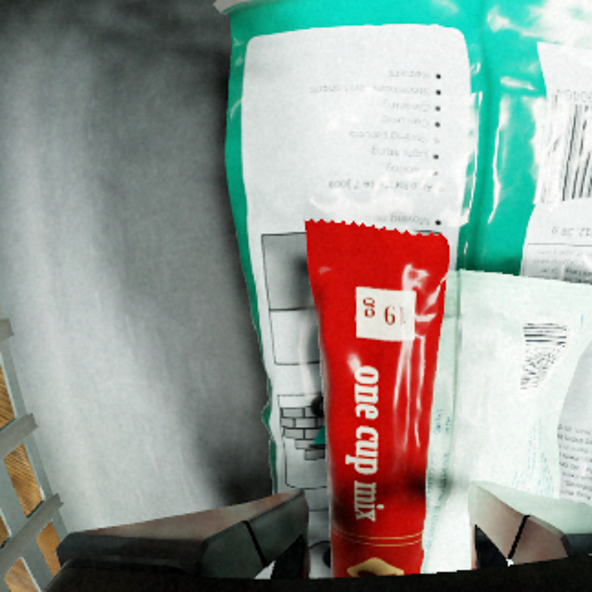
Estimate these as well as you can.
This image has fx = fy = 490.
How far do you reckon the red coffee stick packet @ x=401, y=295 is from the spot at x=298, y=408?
Best guess: 5.5 centimeters.
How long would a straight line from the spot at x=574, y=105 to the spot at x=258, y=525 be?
Just about 12.2 centimeters.
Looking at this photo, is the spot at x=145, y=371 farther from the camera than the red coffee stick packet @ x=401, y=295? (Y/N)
Y.
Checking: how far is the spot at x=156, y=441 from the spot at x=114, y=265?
Roughly 6.7 centimeters.
